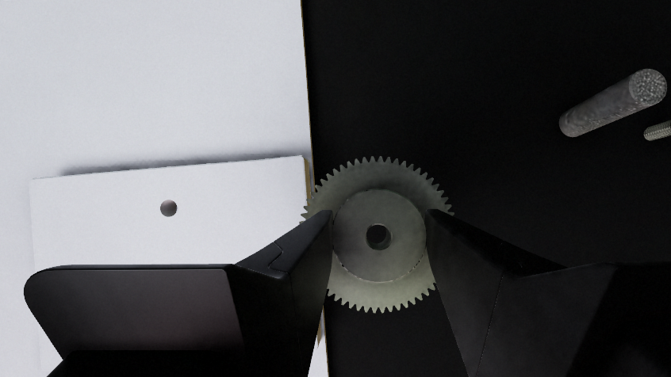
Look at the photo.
<question>How much further along its pointing direction must the tool tip go to reach the level of the larger grey peg @ (x=638, y=96)? Report lengths in mm.</question>
<answer>about 40 mm</answer>
<question>What planar move lines the claw up with the larger grey peg @ (x=638, y=96), no forward motion? Report lengths in mm.</question>
<answer>right by 114 mm, then up by 41 mm</answer>
